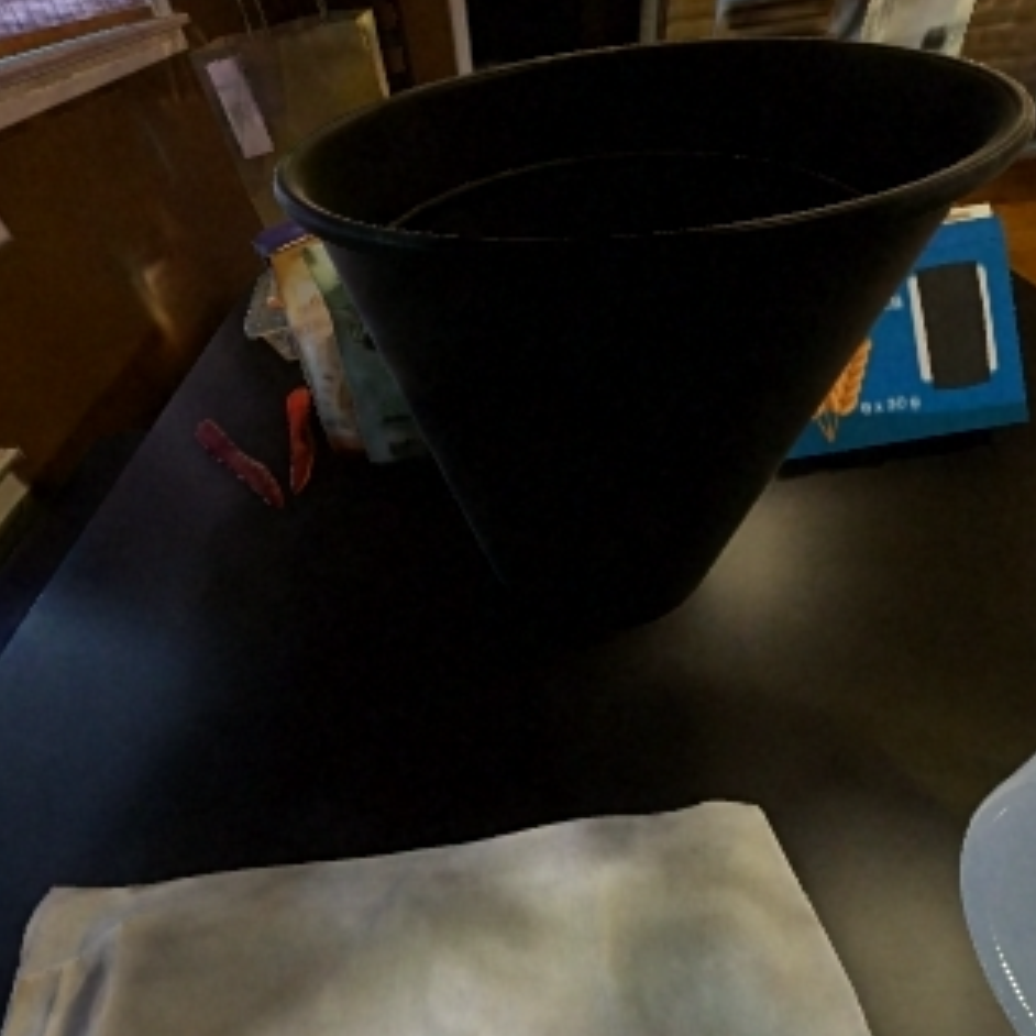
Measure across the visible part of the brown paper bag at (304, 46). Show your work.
Actual size: about 22.5 cm
Edges: (205, 89), (372, 17)
Size in pixels = sqrt((372 - 205)^2 + (89 - 17)^2) = 182 px
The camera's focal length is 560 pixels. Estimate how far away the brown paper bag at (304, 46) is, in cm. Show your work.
Distance = focal length * actual size / size in pixels = 560 * 22.5 / 182 = 69.2 cm
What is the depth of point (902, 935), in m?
0.251
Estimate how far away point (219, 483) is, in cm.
52.7
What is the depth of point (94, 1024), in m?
0.233
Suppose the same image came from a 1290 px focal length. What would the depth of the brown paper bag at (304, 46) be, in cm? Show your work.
Distance = focal length * actual size / size in pixels = 1290 * 22.5 / 182 = 159.5 cm
